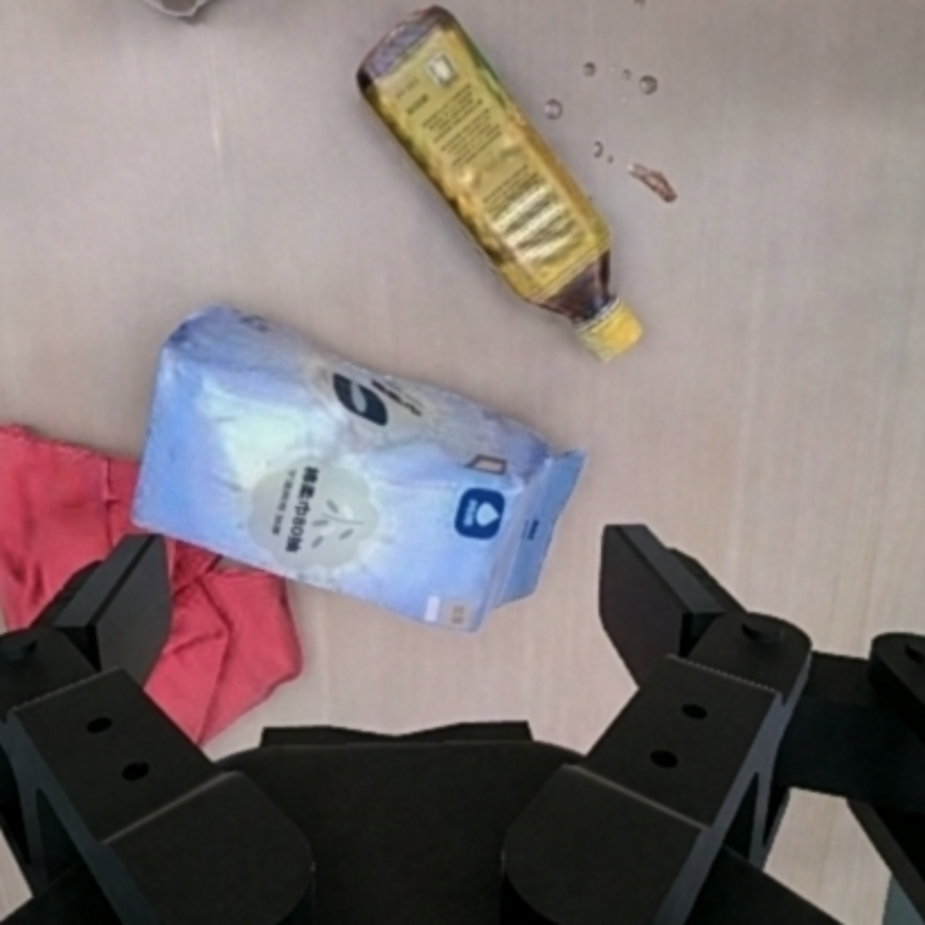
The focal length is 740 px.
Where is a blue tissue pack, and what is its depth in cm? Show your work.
Position in the image: (271, 421)
Opposite edges: (150, 404), (548, 542)
Size in the image = sqrt((548 - 150)**2 + (542 - 404)**2) = 421 px
Physical size ~ 24.4 cm
Distance = focal length * physical size / size in the image = 740 * 24.4 / 421 = 42.9 cm
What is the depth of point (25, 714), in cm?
7.8
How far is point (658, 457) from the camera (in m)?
0.48
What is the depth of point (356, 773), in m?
0.08
